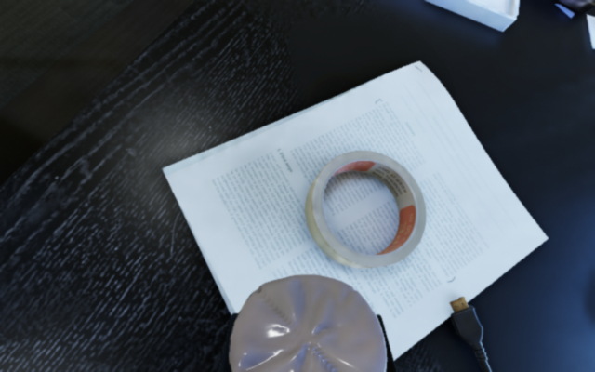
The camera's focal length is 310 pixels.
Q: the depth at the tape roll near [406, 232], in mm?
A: 254 mm.
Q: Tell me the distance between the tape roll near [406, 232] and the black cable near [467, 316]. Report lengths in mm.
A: 86 mm.
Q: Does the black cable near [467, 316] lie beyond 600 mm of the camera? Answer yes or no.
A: No.
